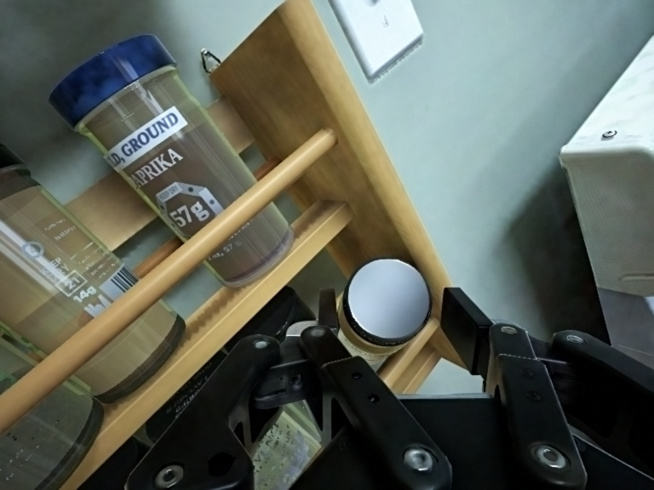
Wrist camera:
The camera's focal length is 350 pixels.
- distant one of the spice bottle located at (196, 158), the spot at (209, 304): The spot at (209, 304).
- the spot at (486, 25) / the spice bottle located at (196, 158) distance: 32.3 centimetres.
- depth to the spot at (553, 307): 47.9 centimetres.
